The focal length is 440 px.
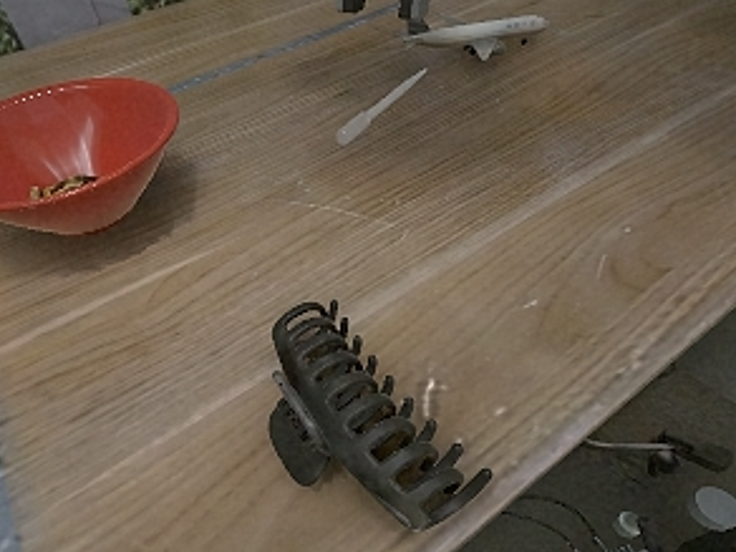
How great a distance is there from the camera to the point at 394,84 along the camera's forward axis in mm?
458

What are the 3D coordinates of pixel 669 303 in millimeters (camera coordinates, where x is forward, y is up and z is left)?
(260, -20, -149)

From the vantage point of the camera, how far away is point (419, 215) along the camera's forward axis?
31.0cm

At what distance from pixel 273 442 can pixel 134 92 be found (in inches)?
11.12

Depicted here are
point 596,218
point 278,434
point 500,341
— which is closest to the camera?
point 278,434

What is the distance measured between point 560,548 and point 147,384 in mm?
1050

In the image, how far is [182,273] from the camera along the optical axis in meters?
0.26

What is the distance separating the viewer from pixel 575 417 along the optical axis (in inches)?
8.06

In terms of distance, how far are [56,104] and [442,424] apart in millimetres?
354

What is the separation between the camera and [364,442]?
6.08 inches

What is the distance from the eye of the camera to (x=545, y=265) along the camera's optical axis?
0.28 metres

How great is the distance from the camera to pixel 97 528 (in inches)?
5.80

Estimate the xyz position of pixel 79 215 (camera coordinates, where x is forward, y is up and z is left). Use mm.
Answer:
(244, 35, 174)

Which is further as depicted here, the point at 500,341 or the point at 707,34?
the point at 707,34

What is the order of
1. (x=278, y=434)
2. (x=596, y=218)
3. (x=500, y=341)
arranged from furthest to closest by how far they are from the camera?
(x=596, y=218) → (x=500, y=341) → (x=278, y=434)

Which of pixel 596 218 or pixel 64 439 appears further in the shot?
pixel 596 218

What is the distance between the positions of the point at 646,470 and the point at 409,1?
45.85 inches

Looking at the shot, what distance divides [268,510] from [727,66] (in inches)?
20.56

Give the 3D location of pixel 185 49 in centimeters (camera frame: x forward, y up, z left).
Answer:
(53.8, 25.7, 22.2)

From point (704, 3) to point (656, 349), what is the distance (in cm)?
50.4

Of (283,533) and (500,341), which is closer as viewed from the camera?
(283,533)

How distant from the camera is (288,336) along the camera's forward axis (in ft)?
0.63

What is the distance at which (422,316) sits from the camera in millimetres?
244
